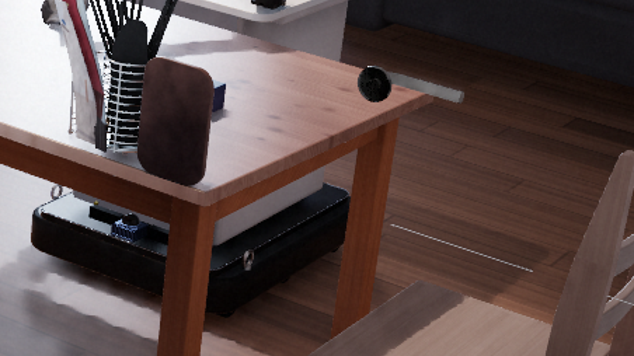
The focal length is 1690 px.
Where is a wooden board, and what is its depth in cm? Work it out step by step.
Location: (164, 114)
Opposite edges: (168, 179), (181, 61)
Span in the image = √((181 − 168)² + (179 − 61)²) = 119 px
True span ≈ 18.5 cm
Depth = focal length × true span ÷ span in the image = 1690 × 18.5 ÷ 119 = 262.7 cm
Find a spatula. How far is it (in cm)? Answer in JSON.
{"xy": [131, 32], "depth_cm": 253.8}
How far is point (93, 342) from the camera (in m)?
3.636
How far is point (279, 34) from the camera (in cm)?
371.7
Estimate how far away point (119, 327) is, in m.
3.716
